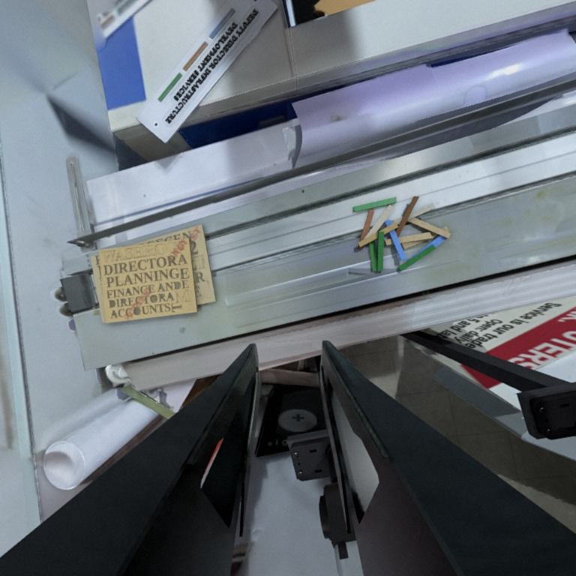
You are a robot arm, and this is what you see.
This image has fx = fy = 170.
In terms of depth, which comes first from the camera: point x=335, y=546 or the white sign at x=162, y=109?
point x=335, y=546

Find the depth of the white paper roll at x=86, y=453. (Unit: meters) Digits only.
0.376

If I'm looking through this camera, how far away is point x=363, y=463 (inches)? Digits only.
2.5

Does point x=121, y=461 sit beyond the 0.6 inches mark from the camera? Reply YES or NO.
YES

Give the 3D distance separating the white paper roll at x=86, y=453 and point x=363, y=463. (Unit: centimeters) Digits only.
63.3

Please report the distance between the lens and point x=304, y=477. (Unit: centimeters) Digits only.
35.0

